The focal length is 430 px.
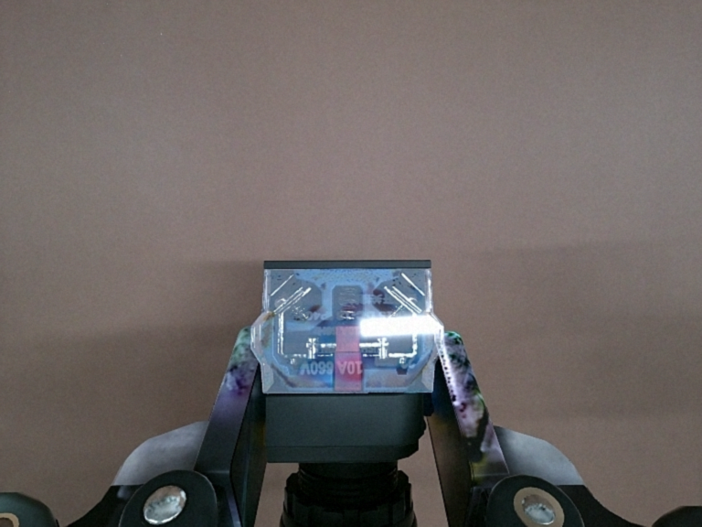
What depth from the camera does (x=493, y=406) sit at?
0.694 feet

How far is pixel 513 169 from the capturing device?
19.3 centimetres

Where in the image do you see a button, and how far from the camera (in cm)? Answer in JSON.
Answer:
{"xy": [364, 384], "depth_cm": 8.2}

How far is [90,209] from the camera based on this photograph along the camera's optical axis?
201 millimetres

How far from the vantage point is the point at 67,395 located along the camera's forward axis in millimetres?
216

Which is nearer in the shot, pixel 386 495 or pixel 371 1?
pixel 386 495

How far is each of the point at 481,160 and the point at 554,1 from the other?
70 millimetres

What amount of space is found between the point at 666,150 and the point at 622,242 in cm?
4.3

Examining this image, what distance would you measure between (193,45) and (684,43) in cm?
20.8

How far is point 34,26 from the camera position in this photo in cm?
18.8

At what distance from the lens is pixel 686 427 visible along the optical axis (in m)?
0.211

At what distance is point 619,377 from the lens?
207 mm

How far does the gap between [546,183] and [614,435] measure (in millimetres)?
128

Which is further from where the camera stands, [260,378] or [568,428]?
[568,428]

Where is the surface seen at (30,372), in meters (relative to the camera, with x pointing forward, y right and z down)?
(0.215, -0.158, 0.054)

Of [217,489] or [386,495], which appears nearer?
[217,489]

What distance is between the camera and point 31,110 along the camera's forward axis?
19.4 centimetres

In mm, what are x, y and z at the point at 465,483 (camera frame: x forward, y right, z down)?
(70, 19, 35)
